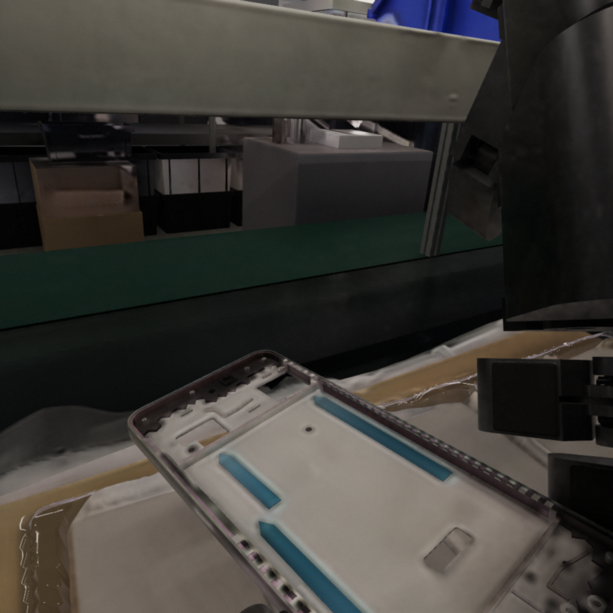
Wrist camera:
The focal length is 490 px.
(1) Point (281, 395) closer than point (94, 61)?
Solution: No.
(2) the depth at point (327, 249)? Answer in mm. Just the number.
Solution: 1364
(3) Estimate the camera's range to point (50, 485). Answer in mm. Just the number.
Solution: 279
(4) Which is at less depth: point (316, 228) or point (252, 457)?
Solution: point (252, 457)
(5) What distance separates point (108, 491) from the camera? Answer in mm. Just the number.
Solution: 261
